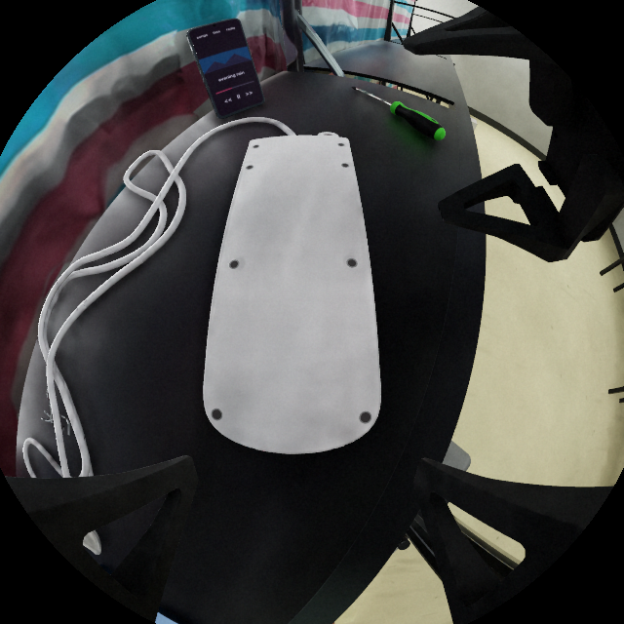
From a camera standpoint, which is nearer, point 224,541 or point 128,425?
point 224,541

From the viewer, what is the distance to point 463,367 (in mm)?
142

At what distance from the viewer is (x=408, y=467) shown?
0.400 ft

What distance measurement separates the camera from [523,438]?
0.718 m

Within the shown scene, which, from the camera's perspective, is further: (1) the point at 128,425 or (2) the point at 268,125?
(2) the point at 268,125

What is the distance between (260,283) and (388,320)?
85 mm

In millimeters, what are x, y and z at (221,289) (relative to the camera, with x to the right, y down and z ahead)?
(-51, -13, 130)

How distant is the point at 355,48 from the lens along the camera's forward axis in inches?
18.71

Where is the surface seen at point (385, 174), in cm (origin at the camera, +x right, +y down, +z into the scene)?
(7.2, -13.5, 20.1)

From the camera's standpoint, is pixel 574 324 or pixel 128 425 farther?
pixel 574 324

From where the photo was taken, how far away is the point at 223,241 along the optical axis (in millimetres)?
140

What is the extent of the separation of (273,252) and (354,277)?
0.049 metres

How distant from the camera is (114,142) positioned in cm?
16.2

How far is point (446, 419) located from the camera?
131mm

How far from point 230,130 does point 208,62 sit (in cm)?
11.5

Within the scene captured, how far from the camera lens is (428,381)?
140 millimetres
